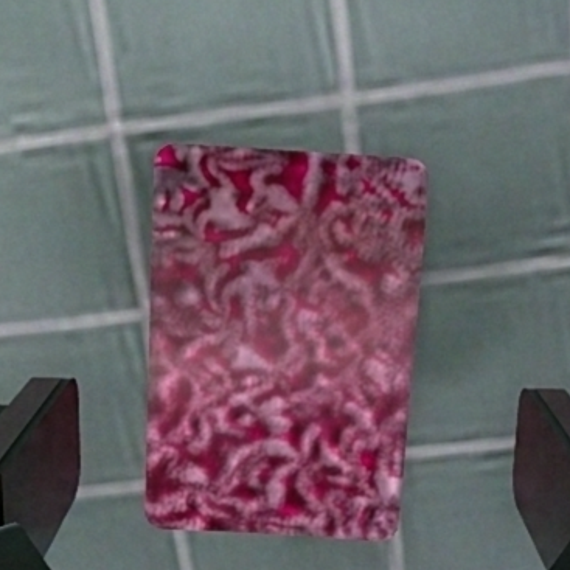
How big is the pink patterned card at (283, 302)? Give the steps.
Real size: about 8.6 cm
Edge pixels: (270, 533), (292, 150)
Apparent size = sqrt((292 - 270)^2 + (533 - 150)^2) = 384 px
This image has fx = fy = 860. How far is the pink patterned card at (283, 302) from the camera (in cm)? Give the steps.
Depth = focal length * real size / apparent size = 860 * 8.6 / 384 = 19.3 cm
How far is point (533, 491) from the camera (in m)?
0.139
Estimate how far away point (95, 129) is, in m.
0.176
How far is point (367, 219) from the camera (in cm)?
17.9
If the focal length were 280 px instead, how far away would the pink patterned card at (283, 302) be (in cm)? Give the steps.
Depth = focal length * real size / apparent size = 280 * 8.6 / 384 = 6.3 cm
